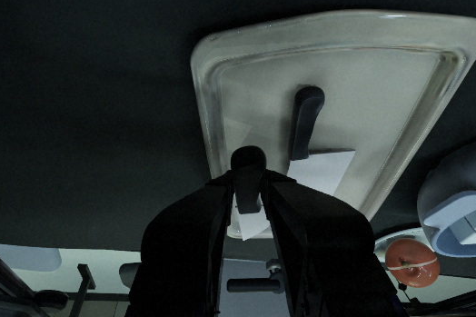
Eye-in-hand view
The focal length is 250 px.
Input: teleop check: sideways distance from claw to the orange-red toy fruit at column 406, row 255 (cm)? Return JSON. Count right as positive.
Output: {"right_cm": 18.7}
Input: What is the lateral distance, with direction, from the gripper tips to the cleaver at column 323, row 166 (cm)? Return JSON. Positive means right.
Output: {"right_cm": 6.3}
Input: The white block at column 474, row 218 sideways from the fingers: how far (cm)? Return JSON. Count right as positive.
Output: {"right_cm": 18.4}
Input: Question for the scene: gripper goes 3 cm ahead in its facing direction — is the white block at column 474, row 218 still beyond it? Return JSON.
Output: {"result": false}
